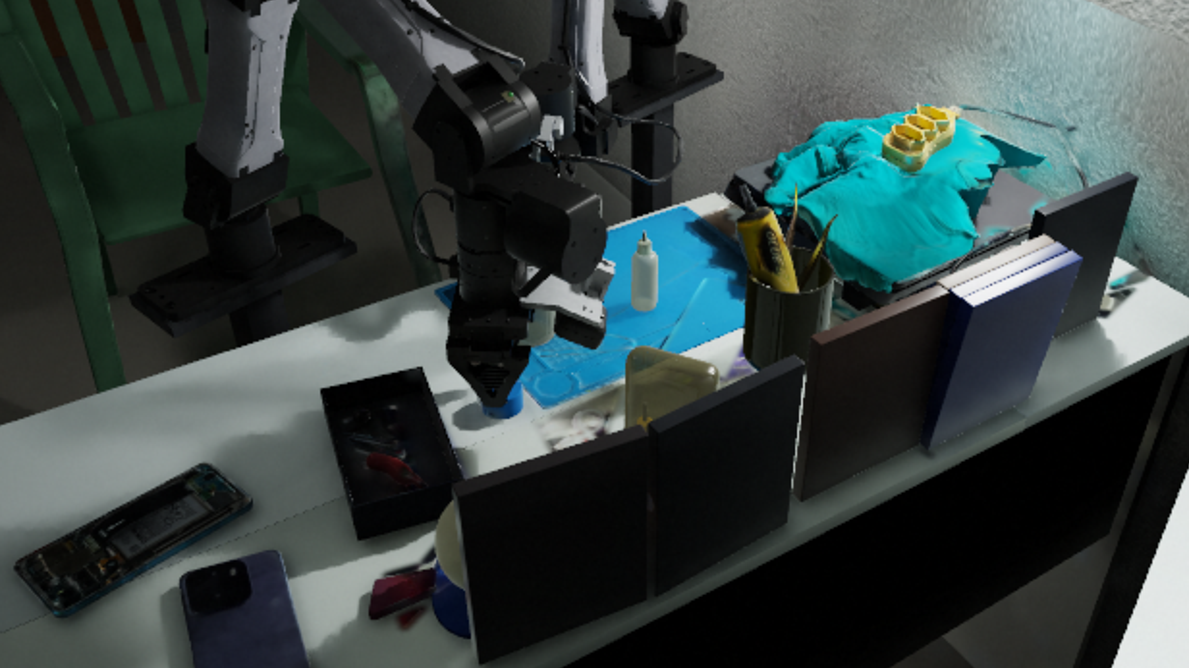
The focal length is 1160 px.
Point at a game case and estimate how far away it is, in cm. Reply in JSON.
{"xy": [572, 566], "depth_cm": 81.9}
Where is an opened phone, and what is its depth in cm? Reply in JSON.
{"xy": [203, 499], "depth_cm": 94.1}
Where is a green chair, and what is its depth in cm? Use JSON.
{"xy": [139, 184], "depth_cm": 199.5}
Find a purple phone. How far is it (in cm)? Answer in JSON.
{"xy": [244, 638], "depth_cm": 82.9}
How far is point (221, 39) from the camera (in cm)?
97.8
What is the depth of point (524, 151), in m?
0.923
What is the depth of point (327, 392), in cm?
101.0
